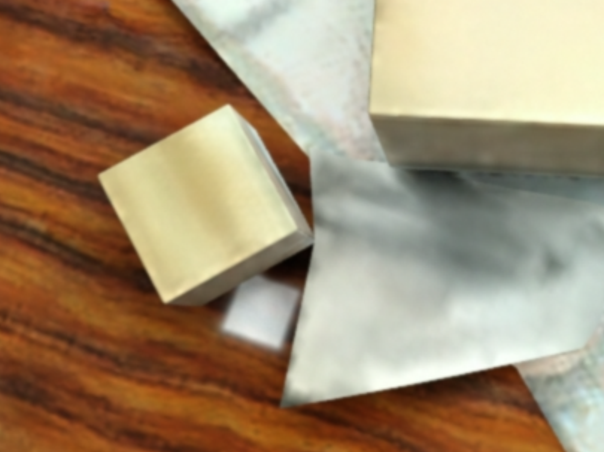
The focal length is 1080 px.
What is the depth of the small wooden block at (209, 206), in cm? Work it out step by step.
Real span ≈ 3.5 cm
Edges: (134, 248), (278, 170)
Span in the image = √((278 − 134)² + (248 − 170)²) = 164 px
Depth = focal length × real span ÷ span in the image = 1080 × 3.5 ÷ 164 = 23.0 cm
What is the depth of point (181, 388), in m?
0.237
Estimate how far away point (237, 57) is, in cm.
24.8
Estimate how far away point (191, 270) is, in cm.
21.3
